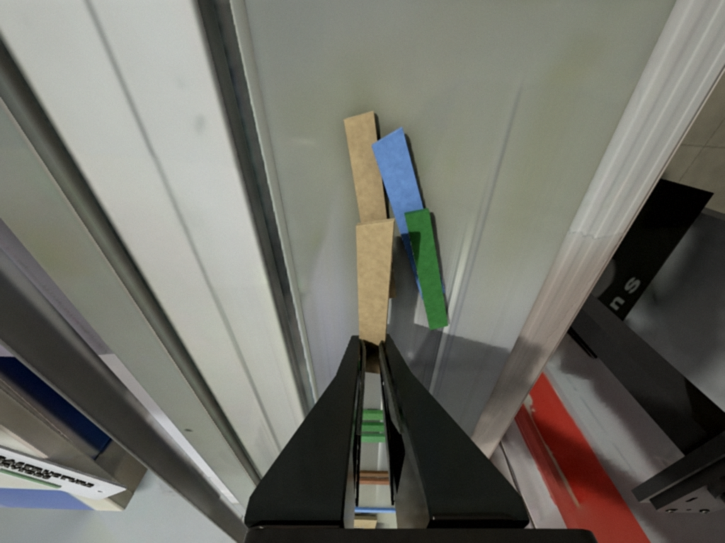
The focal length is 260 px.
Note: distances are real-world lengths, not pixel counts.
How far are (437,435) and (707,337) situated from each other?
95.2cm

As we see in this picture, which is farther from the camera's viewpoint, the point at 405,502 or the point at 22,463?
the point at 22,463

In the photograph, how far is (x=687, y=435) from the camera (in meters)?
0.289

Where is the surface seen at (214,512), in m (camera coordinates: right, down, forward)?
(-0.198, 0.323, 0.349)

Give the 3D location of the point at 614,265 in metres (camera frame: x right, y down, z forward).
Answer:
(0.756, -0.018, 0.784)

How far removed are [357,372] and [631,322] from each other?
41.04 inches

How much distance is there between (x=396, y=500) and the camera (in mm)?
96

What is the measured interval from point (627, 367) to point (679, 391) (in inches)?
1.94

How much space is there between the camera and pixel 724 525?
54.0 cm

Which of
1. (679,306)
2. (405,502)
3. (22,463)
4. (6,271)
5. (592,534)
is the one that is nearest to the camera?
(592,534)

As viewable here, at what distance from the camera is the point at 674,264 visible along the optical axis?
0.683m

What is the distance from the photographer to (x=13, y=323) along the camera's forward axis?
0.152 meters

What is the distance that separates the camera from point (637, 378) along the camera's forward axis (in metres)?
0.342

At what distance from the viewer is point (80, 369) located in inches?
7.36

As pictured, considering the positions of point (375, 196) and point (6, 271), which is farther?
point (6, 271)

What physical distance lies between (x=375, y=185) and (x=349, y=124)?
25mm

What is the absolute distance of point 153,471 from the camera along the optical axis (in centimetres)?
25.1
